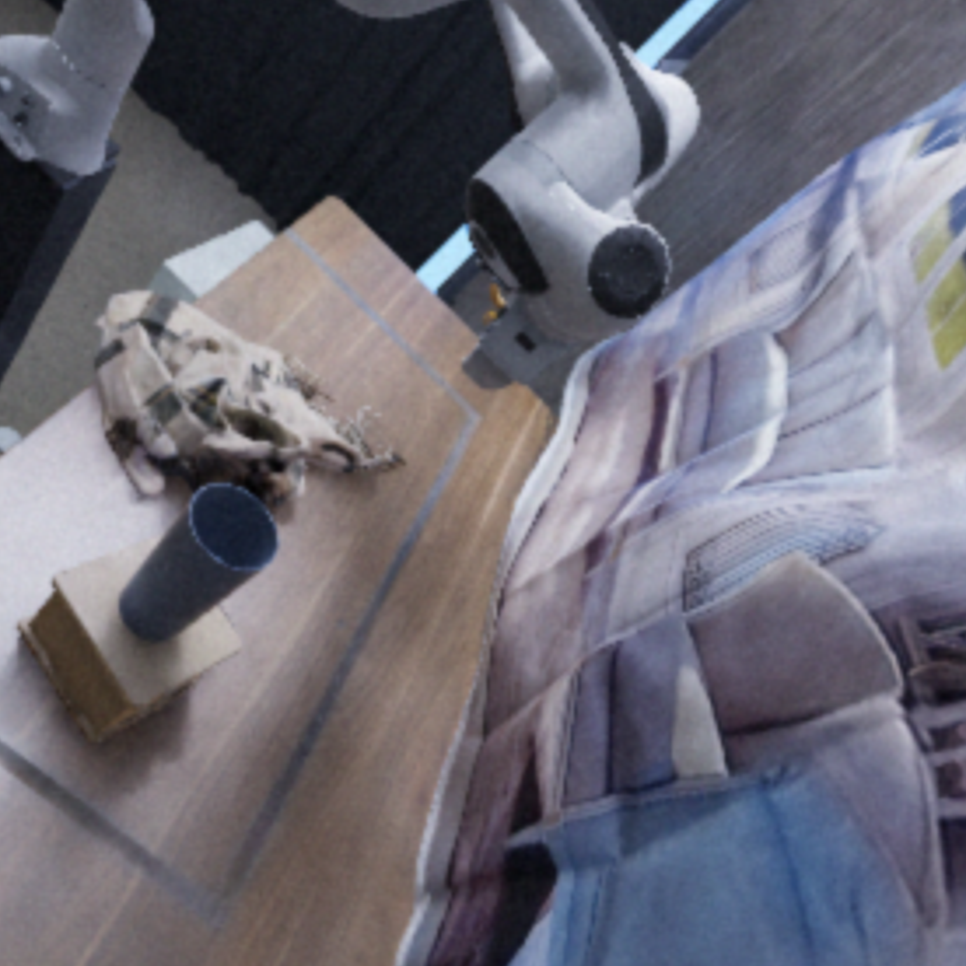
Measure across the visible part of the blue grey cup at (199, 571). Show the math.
Real span: about 7.6 cm
Opposite edges: (163, 536), (225, 597)
Span in the image = sqrt((225 - 163)^2 + (597 - 536)^2) = 87 px
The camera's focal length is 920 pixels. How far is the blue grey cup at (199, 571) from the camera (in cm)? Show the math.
Distance from the camera = focal length * real span / span in the image = 920 * 7.6 / 87 = 80.4 cm
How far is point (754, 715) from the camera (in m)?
0.79
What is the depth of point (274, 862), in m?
1.00
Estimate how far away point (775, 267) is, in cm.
156.1
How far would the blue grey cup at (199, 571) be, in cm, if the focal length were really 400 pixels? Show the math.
Distance from the camera = focal length * real span / span in the image = 400 * 7.6 / 87 = 34.9 cm
